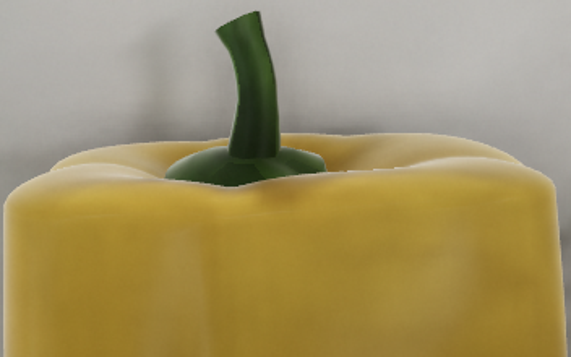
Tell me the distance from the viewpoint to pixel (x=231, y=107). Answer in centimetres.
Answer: It's about 10.8 centimetres away.
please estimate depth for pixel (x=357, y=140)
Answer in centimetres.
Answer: Depth: 9.8 centimetres.
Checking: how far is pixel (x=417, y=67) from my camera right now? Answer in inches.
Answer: It's 4.5 inches away.
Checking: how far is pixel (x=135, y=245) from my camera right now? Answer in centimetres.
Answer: Its depth is about 5.7 centimetres.
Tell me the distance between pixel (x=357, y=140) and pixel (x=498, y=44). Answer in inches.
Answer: The distance is about 1.4 inches.
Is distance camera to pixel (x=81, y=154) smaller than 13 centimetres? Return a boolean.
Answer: True
